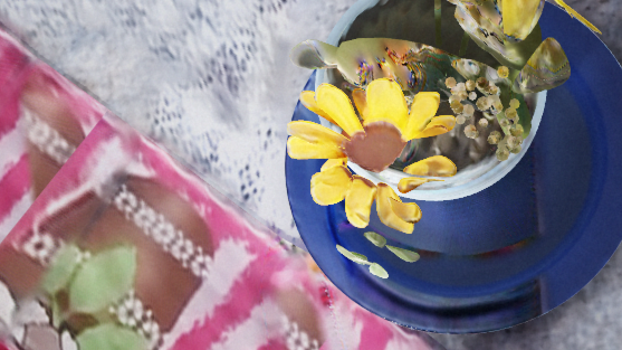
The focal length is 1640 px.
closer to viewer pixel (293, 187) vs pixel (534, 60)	pixel (534, 60)
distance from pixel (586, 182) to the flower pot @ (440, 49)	14.2 cm
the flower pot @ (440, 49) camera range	82.3 cm
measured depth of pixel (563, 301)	88.0 cm
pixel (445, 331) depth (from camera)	88.9 cm
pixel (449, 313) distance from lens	89.3 cm
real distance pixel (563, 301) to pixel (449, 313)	6.2 cm
